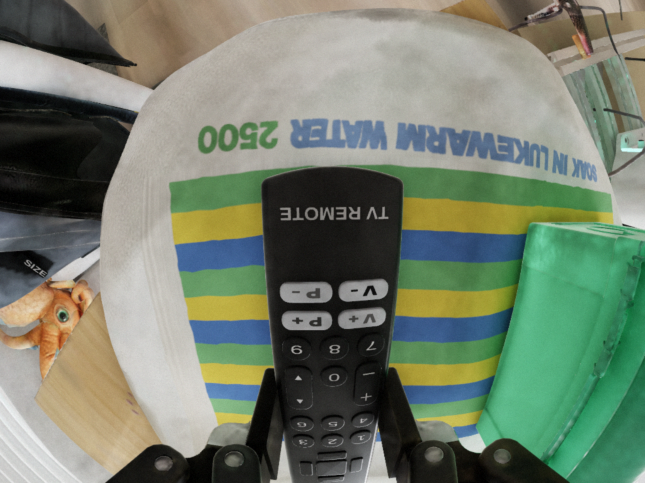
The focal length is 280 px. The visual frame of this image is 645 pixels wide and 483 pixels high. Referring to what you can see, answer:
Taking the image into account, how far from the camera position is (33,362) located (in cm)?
52.3

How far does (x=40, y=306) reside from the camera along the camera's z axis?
0.49m

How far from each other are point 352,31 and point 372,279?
92mm

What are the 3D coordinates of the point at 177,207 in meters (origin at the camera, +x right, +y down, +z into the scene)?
(-0.057, -0.013, 0.101)

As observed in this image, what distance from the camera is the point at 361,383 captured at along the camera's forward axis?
8.2cm

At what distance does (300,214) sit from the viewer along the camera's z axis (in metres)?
0.07

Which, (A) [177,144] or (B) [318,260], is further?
(A) [177,144]

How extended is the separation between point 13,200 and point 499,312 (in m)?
0.35

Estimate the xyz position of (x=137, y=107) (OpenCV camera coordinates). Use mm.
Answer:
(-256, -186, 303)

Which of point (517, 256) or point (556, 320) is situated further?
point (517, 256)

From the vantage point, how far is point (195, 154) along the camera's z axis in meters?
0.10

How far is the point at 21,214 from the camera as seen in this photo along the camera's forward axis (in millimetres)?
132

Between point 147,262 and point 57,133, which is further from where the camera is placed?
point 57,133

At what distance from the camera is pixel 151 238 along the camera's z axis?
0.340ft

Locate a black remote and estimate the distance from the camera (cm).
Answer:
(353,307), 7.6 cm

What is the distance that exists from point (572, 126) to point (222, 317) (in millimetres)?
201

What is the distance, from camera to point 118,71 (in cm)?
88.1

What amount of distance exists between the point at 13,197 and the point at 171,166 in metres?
0.20
